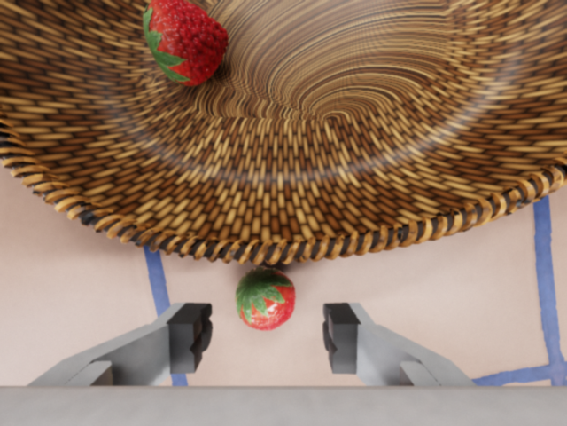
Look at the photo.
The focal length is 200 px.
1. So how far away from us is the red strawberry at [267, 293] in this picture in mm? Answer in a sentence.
The red strawberry at [267, 293] has a depth from the camera of 92 mm.
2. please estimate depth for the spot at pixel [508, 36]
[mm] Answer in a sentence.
Looking through the camera, the spot at pixel [508, 36] is about 109 mm away.
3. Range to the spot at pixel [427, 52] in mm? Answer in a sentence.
The distance between the camera and the spot at pixel [427, 52] comes out to 112 mm.
